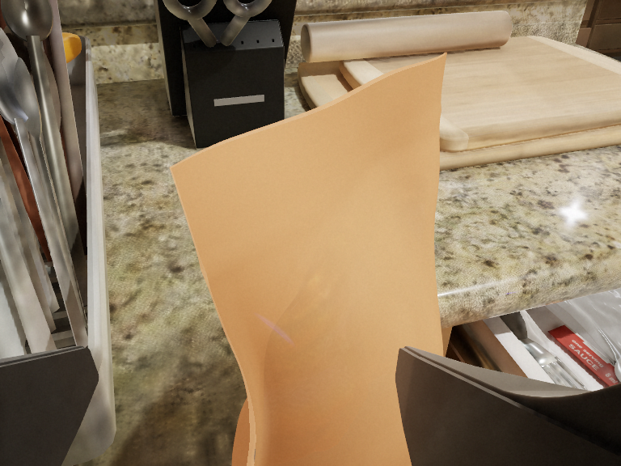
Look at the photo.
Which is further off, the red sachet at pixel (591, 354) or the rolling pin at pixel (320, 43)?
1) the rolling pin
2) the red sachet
1)
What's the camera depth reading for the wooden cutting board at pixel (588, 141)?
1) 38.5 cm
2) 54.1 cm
2)
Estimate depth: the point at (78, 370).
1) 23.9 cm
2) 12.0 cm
2)
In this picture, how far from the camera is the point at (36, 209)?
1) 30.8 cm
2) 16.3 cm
1)
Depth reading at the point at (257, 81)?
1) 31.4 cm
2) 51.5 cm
2)
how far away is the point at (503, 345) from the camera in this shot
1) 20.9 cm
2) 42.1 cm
2)
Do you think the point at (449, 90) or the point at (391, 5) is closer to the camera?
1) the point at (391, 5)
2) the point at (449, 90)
2)
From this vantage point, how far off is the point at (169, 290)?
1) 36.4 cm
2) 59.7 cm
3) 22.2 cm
1)
